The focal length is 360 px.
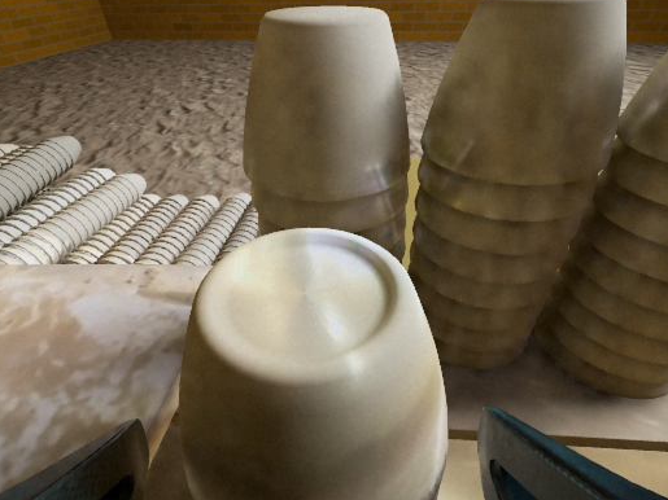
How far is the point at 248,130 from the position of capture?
130 mm

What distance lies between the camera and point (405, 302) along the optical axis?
0.205ft

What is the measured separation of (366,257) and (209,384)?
0.04 m

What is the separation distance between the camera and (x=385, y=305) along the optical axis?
0.06m

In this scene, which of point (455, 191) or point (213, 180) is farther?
point (213, 180)

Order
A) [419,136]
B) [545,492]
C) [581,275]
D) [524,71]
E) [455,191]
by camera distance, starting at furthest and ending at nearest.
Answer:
[419,136] → [581,275] → [455,191] → [524,71] → [545,492]

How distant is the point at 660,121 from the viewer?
12.3 centimetres

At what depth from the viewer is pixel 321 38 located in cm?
10.7

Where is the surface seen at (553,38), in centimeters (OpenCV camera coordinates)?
(6.2, -6.0, 10.9)

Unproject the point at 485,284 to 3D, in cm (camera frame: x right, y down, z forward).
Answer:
(6.4, 1.5, 15.4)

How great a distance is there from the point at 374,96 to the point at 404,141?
2.3 centimetres

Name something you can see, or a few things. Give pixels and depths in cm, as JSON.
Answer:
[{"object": "clay cup", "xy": [274, 402], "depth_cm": 5.2}]

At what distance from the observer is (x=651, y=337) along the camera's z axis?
0.15 metres

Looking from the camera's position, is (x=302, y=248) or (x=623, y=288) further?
(x=623, y=288)

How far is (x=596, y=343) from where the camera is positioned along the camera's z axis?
167mm

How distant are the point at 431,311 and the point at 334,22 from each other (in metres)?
0.13

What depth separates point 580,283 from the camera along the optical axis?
0.544 feet

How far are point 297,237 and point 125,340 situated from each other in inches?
6.20
